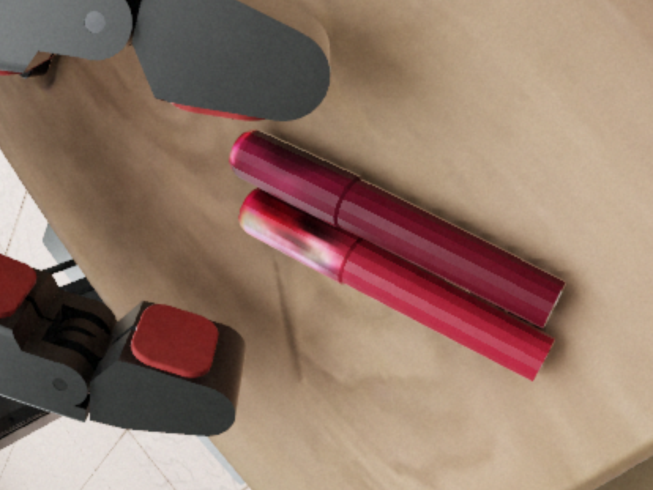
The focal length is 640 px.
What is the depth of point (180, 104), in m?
0.171
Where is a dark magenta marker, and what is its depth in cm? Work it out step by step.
Pixel: (421, 248)
Opposite edges: (340, 197), (554, 304)
Apparent size = √((554 - 340)² + (304 - 197)²) = 239 px
Physical size ≈ 8.1 cm
Depth = focal length · physical size / apparent size = 640 · 8.1 / 239 = 21.7 cm
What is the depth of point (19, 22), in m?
0.155
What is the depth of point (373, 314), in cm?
25.0
